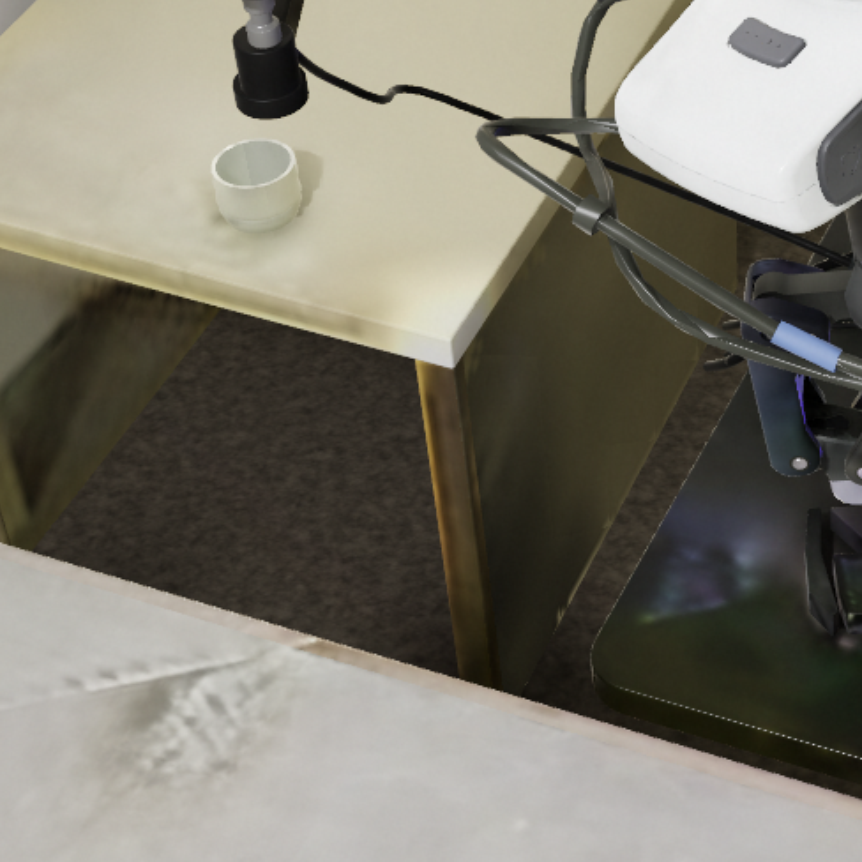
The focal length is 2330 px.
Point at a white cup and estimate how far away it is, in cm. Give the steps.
Location: (257, 191)
Edges: (248, 139), (265, 233)
Span in pixels = √((265 − 248)² + (233 − 139)²) = 96 px
Actual span ≈ 7.5 cm
Depth = focal length × actual span / span in pixels = 2330 × 7.5 / 96 = 182.0 cm
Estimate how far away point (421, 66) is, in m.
1.918
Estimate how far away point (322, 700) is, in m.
1.018
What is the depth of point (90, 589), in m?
1.071
